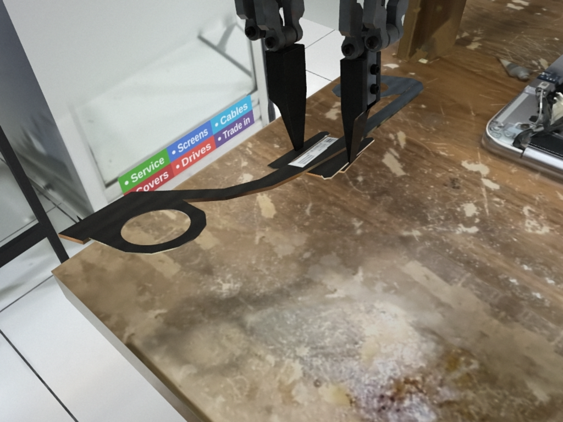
The camera is separated from the spot at pixel (550, 134) by 44.9 centimeters.
The vector from the spot at pixel (540, 171) to the spot at pixel (226, 196) has a length of 26.2 centimeters.
The spot at pixel (226, 196) is at a depth of 29.3 centimeters.
The spot at pixel (540, 171) is at a depth of 43.5 centimeters.
Of the two, the spot at pixel (551, 95) and the spot at pixel (149, 203), the farther is the spot at pixel (551, 95).
